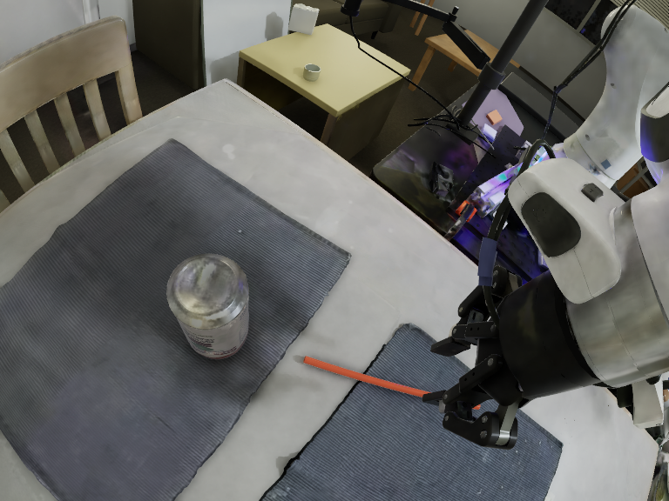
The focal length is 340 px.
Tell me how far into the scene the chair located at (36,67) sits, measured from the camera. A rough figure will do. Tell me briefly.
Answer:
It's 33 cm away.
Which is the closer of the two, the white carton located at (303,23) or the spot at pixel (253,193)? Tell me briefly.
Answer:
I'd say the spot at pixel (253,193).
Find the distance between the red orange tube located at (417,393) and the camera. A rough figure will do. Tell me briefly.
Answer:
Close to 35 cm.
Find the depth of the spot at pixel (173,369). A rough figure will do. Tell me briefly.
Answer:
The depth is 31 cm.
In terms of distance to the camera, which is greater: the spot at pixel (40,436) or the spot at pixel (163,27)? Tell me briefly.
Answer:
Farther: the spot at pixel (163,27)
